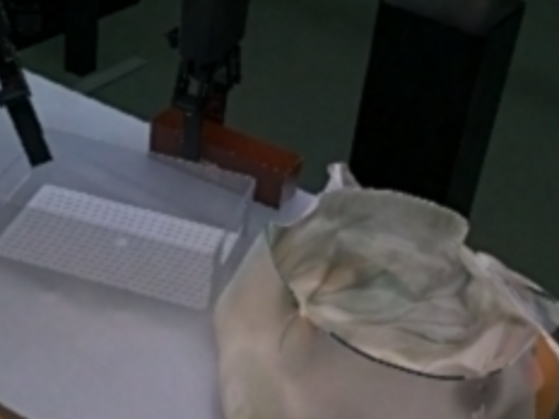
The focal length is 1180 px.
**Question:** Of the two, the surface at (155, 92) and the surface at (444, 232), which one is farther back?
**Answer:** the surface at (155, 92)

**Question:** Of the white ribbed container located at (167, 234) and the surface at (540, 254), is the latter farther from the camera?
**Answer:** yep

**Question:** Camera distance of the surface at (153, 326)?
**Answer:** 1.18 metres

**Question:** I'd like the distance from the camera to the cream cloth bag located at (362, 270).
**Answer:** 1.25 metres

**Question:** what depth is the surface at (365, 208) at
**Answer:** 1.25 metres

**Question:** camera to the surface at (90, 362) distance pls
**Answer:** 1.12 metres

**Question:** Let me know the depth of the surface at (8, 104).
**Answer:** 1.11 metres

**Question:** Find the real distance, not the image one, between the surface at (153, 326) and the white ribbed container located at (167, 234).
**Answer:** 0.15 metres

